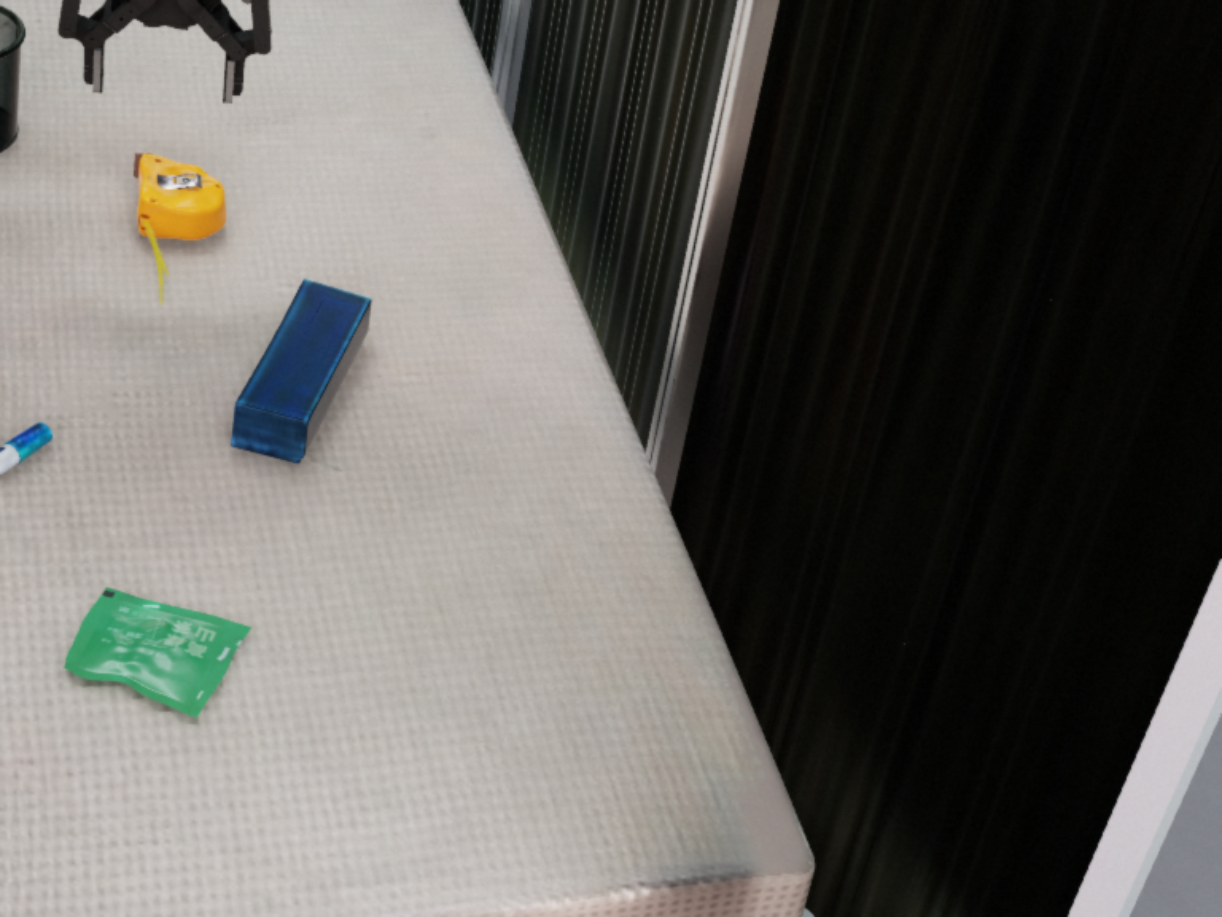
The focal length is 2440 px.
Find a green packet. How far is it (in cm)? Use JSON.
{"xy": [179, 648], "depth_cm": 153.6}
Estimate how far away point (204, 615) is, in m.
1.569
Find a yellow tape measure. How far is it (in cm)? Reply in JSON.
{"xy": [171, 215], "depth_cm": 185.0}
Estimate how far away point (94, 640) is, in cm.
153.4
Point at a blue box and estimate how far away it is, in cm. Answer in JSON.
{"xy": [322, 331], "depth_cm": 175.0}
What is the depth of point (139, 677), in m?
1.514
